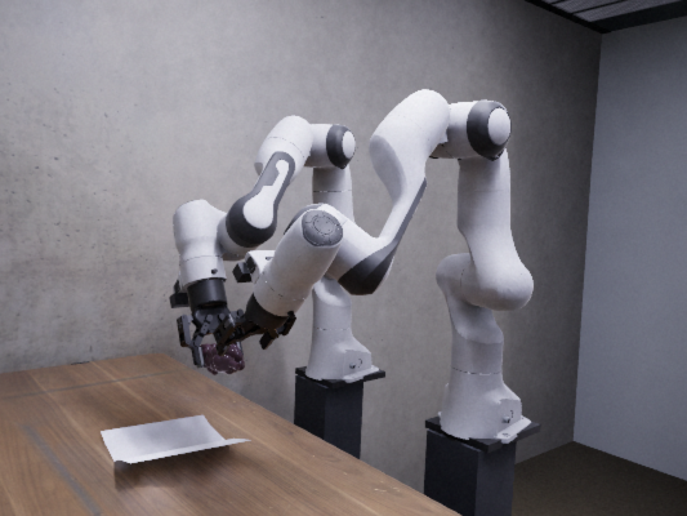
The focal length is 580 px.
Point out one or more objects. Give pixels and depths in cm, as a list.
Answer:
- white paper [182,428]: 123.0 cm

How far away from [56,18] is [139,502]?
133.0 cm

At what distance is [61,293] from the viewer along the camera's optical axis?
1.658 m

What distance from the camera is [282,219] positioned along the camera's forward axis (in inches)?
82.93

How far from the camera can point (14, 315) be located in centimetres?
158.9

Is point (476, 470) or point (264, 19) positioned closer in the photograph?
point (476, 470)

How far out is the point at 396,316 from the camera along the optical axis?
250.7 cm

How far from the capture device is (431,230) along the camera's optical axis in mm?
2599

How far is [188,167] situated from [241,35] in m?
0.487

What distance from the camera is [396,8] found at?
2.354 meters

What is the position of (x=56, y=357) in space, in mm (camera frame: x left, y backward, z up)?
(832, -1664, -289)

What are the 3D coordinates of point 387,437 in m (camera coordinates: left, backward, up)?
(-0.192, -2.534, -0.789)

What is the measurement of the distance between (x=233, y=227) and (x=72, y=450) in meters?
0.529

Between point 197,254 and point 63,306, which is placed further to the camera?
point 63,306

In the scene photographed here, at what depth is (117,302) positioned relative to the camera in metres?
1.761

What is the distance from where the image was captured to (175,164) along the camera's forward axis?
6.034 feet

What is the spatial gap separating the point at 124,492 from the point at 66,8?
132.7cm

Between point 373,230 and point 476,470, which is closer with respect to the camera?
point 476,470
